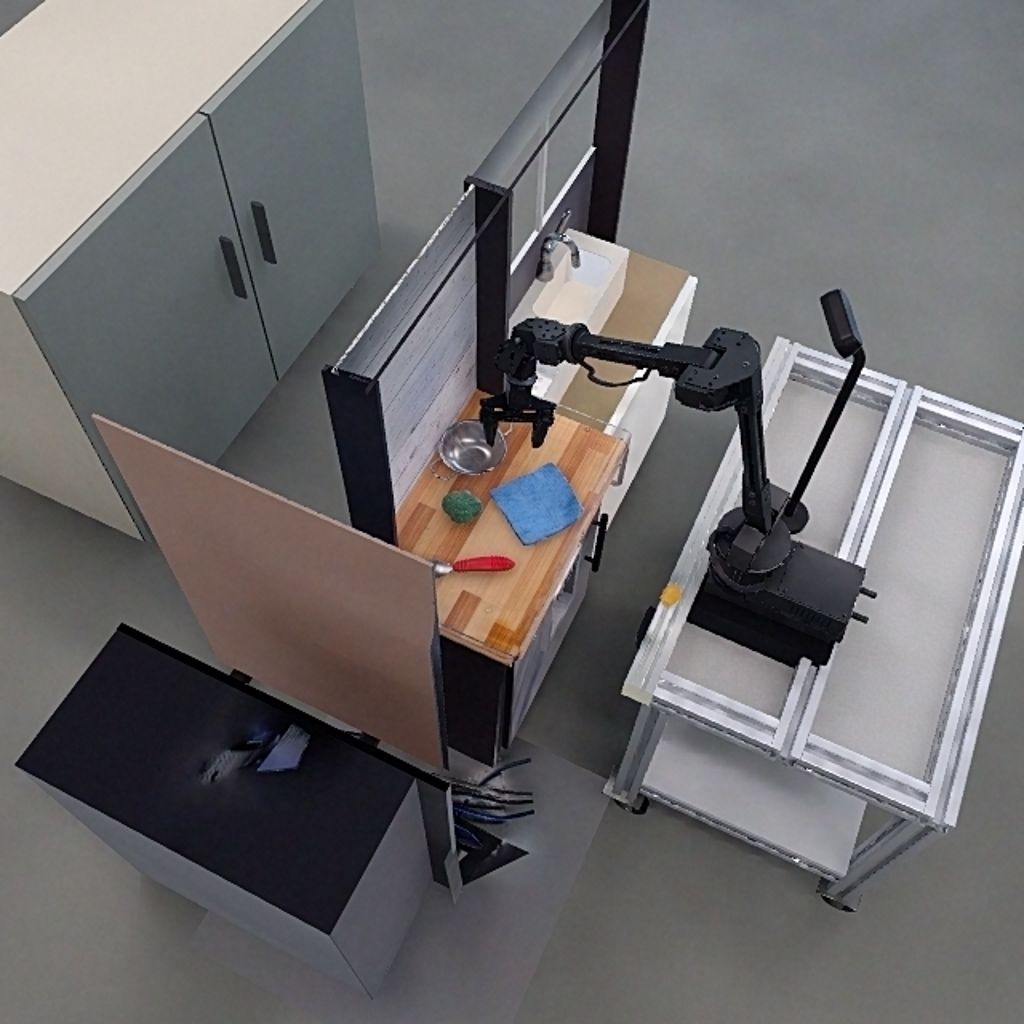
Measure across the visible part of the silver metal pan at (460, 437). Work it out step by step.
Real span ≈ 9.9 cm
Opposite edges: (438, 449), (507, 449)
Span in pixels = 507 - 438 = 69 px
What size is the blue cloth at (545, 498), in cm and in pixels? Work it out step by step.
Real span ≈ 10.5 cm
Opposite edges: (508, 521), (569, 485)
Span in pixels = sqrt((569 - 508)^2 + (521 - 485)^2) = 71 px
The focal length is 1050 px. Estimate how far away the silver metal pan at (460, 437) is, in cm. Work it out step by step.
Depth = focal length * real span / span in pixels = 1050 * 9.9 / 69 = 150.7 cm
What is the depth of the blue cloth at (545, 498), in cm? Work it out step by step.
Depth = focal length * real span / span in pixels = 1050 * 10.5 / 71 = 155.3 cm
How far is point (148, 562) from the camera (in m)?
2.024
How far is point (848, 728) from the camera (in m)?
1.378
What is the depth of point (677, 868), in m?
1.742
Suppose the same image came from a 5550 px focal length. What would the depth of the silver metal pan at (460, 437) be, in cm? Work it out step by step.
Depth = focal length * real span / span in pixels = 5550 * 9.9 / 69 = 796.3 cm
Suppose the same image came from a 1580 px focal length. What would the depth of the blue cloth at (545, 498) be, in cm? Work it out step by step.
Depth = focal length * real span / span in pixels = 1580 * 10.5 / 71 = 233.7 cm
